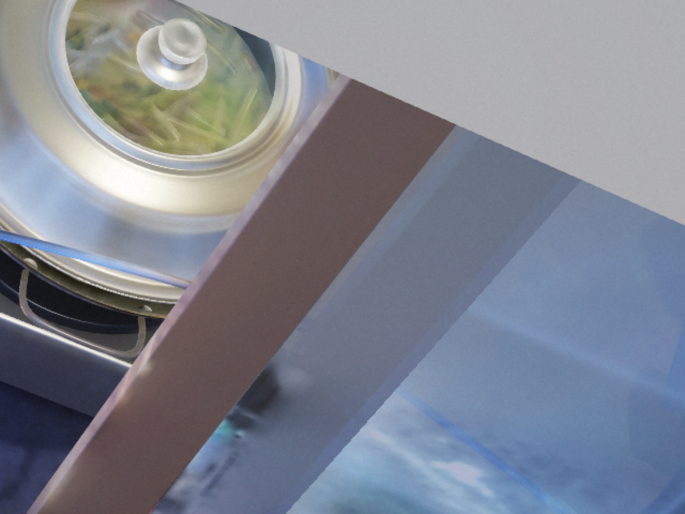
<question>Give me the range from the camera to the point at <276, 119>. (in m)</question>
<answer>2.30</answer>
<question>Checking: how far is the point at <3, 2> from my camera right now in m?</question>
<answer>2.28</answer>
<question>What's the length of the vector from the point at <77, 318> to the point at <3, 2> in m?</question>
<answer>0.24</answer>
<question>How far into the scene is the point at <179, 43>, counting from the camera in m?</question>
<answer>2.27</answer>
